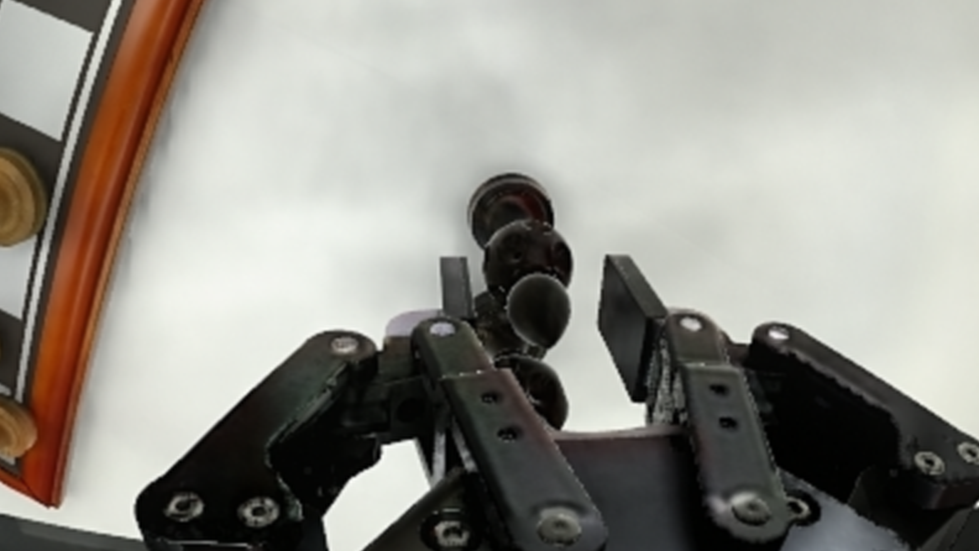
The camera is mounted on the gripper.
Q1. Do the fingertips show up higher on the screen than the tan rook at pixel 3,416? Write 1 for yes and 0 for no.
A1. 1.

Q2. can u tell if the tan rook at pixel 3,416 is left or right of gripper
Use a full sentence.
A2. In the photo, the tan rook at pixel 3,416 is found to the left of the gripper.

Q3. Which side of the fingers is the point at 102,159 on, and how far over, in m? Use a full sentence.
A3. Compared with the fingertips, the point at 102,159 sits off to the side by 0.136 metres left.

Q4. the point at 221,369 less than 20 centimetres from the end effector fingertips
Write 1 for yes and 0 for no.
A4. 1

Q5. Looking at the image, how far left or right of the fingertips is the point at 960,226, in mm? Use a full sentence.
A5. To be in line with the point at 960,226, the fingertips should slide 214 millimetres right.

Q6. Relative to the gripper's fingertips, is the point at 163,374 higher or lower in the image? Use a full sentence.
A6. The point at 163,374 is lower in the image.

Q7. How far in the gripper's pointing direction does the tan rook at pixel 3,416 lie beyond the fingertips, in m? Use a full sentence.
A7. Counting only the direction the gripper points, the tan rook at pixel 3,416 is ahead of the jaw tips by 0.034 metres.

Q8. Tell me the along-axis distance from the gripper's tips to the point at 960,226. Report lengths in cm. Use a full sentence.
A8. Along where the gripper points, the separation between its tips and the point at 960,226 is 6.0 centimetres.

